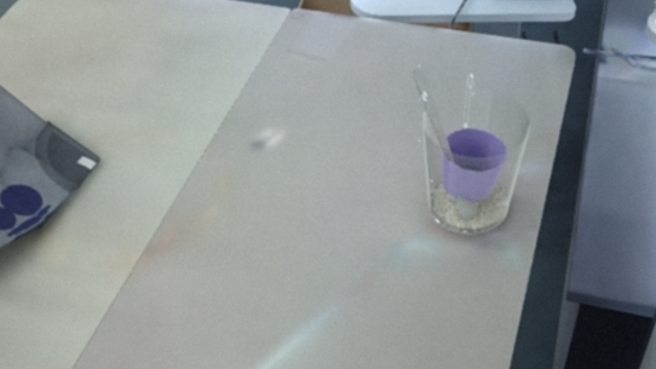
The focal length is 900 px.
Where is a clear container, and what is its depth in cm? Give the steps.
Pixel: (464, 197)
Edges: (469, 73), (487, 230)
Size in the image = √((487 − 469)² + (230 − 73)²) = 158 px
Actual size ≈ 16.3 cm
Distance = focal length × actual size ÷ size in the image = 900 × 16.3 ÷ 158 = 92.8 cm
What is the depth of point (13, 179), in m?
0.993
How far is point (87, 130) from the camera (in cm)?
109.3
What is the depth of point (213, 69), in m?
1.163
